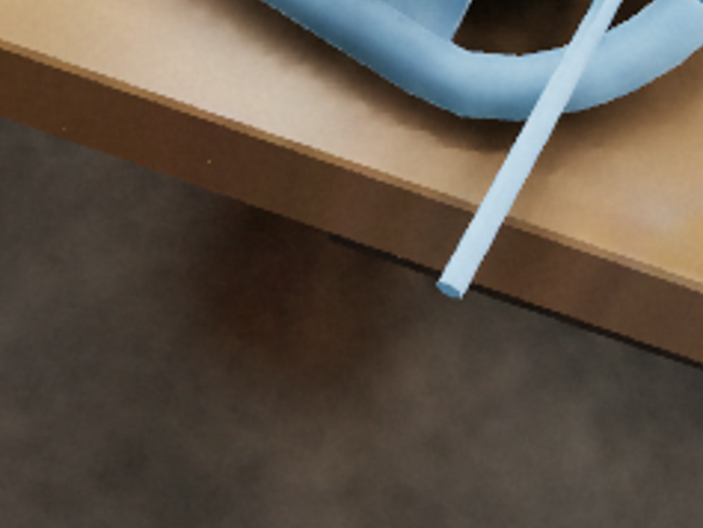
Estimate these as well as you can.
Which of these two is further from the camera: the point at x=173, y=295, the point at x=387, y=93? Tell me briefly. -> The point at x=173, y=295 is the more distant one.
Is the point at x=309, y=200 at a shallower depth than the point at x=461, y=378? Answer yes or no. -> Yes.
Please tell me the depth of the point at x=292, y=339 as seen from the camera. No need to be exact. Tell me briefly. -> Roughly 103 cm from the viewpoint.
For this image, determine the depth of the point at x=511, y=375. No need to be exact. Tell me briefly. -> About 104 cm.
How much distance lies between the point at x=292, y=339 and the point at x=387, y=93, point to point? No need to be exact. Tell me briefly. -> Somewhere around 82 cm.
